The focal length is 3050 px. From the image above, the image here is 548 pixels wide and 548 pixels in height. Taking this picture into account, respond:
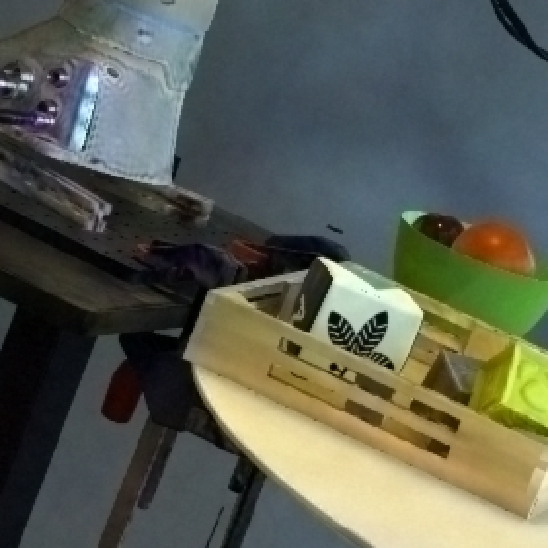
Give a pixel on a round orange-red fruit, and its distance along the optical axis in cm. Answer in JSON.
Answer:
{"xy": [476, 244], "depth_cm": 251.8}

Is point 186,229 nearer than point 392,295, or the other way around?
point 392,295

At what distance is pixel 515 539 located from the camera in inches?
81.54

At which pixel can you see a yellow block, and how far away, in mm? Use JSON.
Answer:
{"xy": [519, 391], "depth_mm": 2139}

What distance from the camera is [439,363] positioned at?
221.7 cm

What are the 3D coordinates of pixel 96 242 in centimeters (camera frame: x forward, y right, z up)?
(257.2, -14.9, 2.6)

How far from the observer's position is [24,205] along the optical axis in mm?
2608

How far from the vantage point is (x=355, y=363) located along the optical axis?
216.3cm

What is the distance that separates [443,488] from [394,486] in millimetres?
54

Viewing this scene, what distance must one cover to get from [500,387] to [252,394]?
179 millimetres

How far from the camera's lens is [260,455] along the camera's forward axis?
2.04 metres

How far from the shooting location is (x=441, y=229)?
8.476ft

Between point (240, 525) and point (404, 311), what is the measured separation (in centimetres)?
59.8

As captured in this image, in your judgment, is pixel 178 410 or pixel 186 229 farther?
pixel 186 229

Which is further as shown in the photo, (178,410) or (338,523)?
(178,410)

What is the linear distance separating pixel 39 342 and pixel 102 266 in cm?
18.2

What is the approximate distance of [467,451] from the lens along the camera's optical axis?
213.9 cm

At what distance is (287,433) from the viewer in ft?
6.95

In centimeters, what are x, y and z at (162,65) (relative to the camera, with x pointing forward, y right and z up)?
(266.3, -9.7, 18.2)
